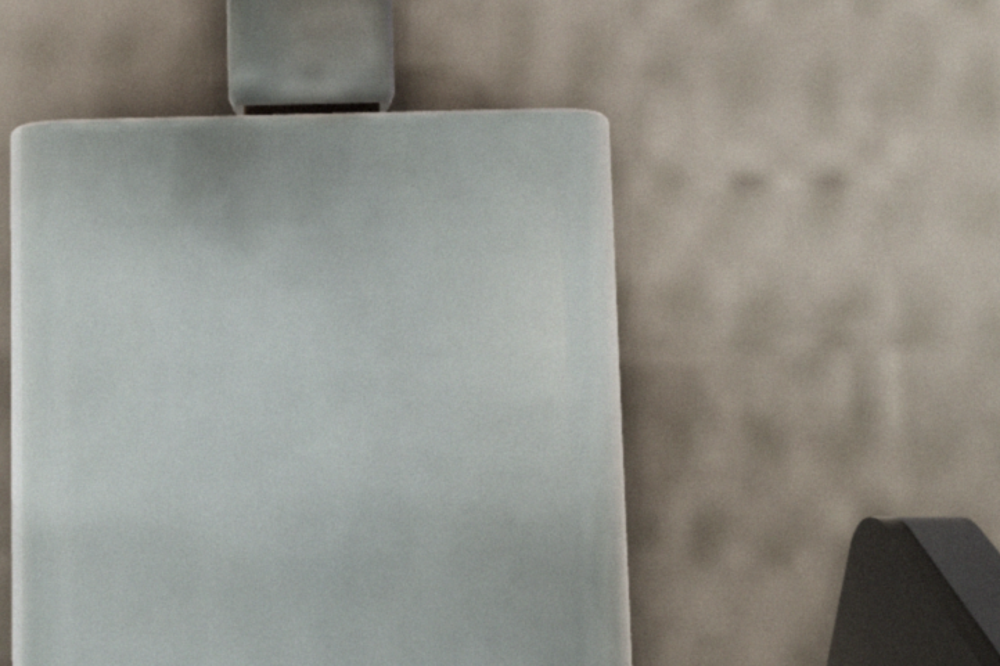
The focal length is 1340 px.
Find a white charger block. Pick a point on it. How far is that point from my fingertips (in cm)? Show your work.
Where the fingertips would meet: pixel (361, 597), depth ≈ 10.6 cm
White charger block: pixel (299, 366), depth ≈ 10.5 cm
Ahead = object depth − fingertip depth = 10.5 − 10.6 = -0.1 cm
Right of the fingertips ≈ -0.5 cm
Down from the fingertips ≈ -1.8 cm
Distance = √(ahead² + right² + down²) = √((-0.1)² + (-0.5)² + (-1.8)²) = 1.9 cm
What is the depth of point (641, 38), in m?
0.135
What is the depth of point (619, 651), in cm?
10.4
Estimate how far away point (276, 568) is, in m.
0.103
